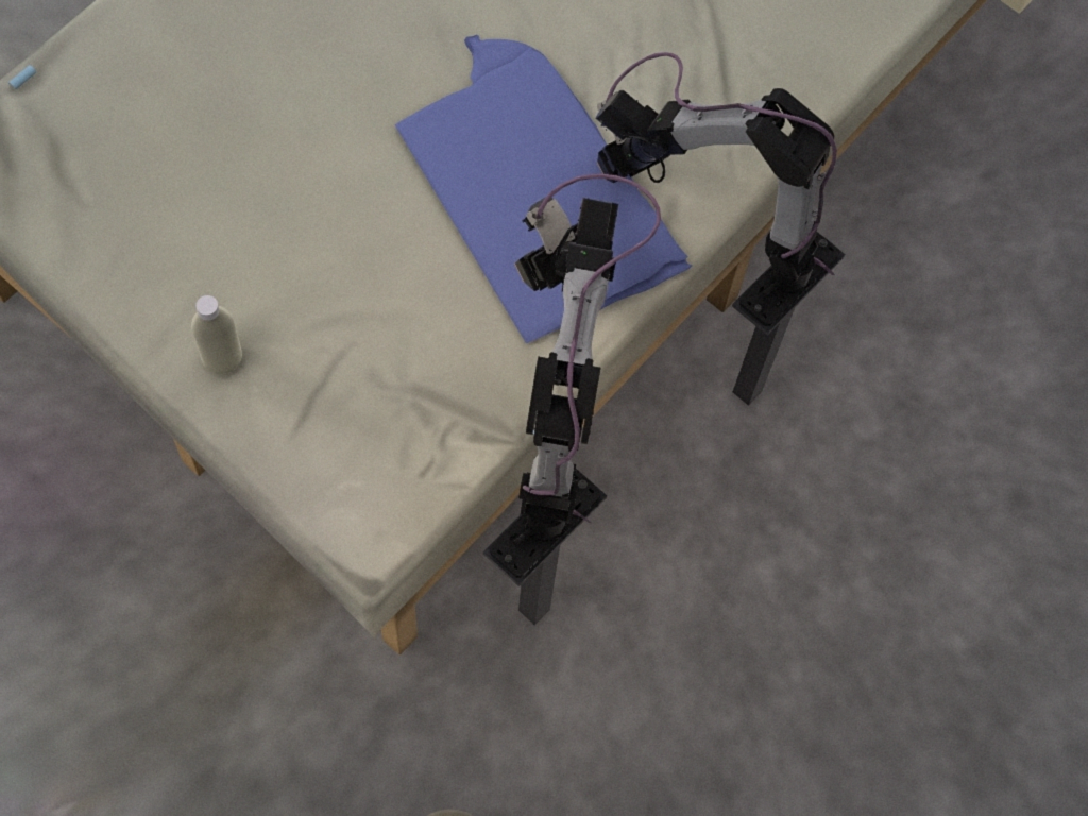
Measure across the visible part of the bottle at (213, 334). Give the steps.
Real size: about 6.7 cm
Endpoints: (195, 340), (235, 328)
Size in pixels = sqrt((235 - 195)^2 + (340 - 328)^2) = 42 px
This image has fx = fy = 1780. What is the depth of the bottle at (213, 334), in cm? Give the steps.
Distance from the camera = focal length * real size / size in pixels = 1780 * 6.7 / 42 = 284.0 cm
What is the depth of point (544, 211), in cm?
277.5
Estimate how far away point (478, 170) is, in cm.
312.7
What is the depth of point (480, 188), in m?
3.114
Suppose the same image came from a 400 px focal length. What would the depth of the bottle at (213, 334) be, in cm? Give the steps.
Distance from the camera = focal length * real size / size in pixels = 400 * 6.7 / 42 = 63.8 cm
